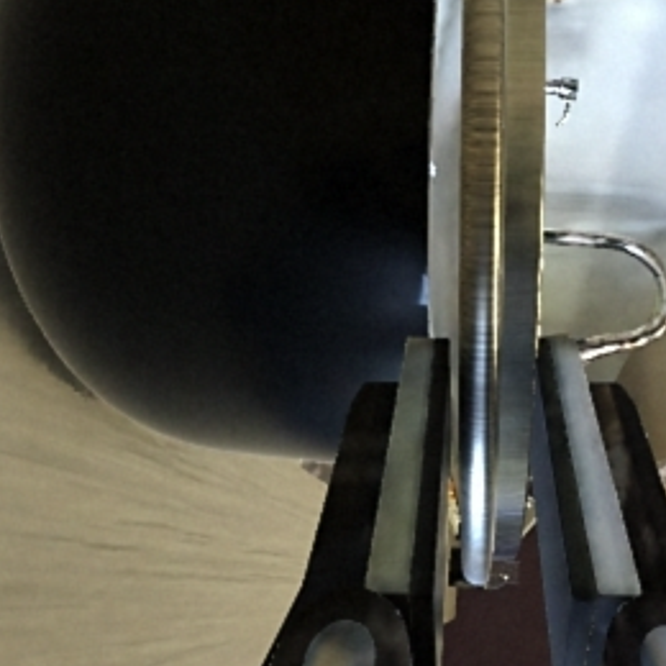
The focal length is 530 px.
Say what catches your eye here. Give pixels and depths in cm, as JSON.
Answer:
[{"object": "clear glass pot lid", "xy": [480, 254], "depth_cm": 6.7}, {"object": "chrome sink faucet spout", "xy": [662, 316], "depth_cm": 73.1}]

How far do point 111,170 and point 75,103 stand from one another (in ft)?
0.048

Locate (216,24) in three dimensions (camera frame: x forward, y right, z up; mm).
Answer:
(96, -22, 60)

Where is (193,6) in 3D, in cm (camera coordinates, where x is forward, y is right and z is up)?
(9.7, -2.6, 6.4)

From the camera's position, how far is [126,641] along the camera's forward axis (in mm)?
240

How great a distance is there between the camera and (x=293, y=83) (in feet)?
0.306

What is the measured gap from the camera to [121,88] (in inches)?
4.16

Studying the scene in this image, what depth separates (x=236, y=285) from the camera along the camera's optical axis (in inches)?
4.59

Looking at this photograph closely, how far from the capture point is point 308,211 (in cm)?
10.2

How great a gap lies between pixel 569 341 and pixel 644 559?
29 mm

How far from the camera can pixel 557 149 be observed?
78.5 centimetres

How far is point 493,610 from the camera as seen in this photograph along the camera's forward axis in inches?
70.70

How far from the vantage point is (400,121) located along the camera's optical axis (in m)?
0.088
